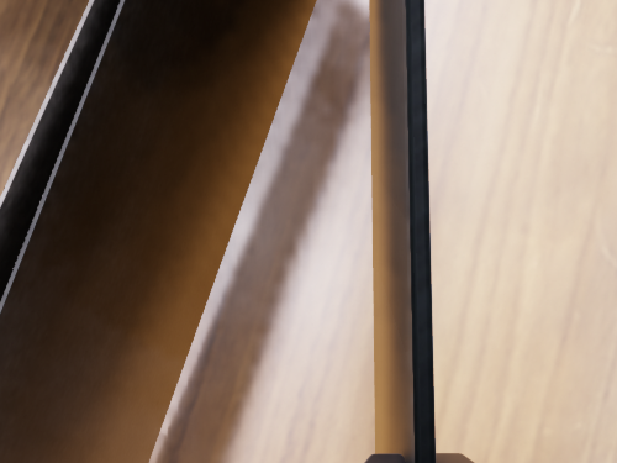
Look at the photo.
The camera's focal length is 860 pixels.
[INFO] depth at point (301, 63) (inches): 9.7
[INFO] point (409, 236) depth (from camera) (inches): 3.7
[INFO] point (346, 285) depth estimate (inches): 9.3
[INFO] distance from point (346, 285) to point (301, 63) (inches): 2.6
